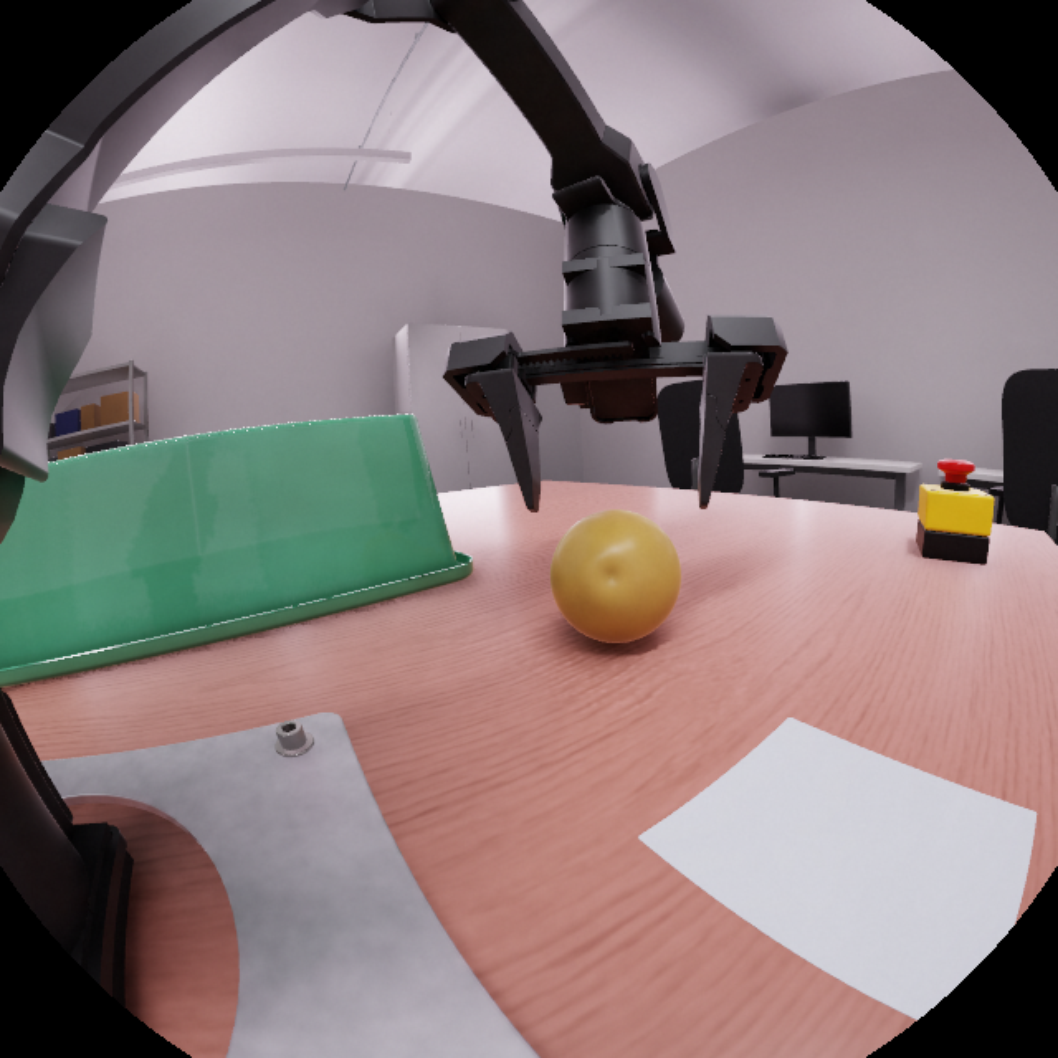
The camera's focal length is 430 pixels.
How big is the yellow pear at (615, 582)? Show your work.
True size ~ 6.0 cm
Opposite edges: (615, 509), (615, 643)
Apparent size = 643 - 509 = 134 px
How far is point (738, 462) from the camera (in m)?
1.714
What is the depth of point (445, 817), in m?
0.100
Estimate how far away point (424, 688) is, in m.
0.171
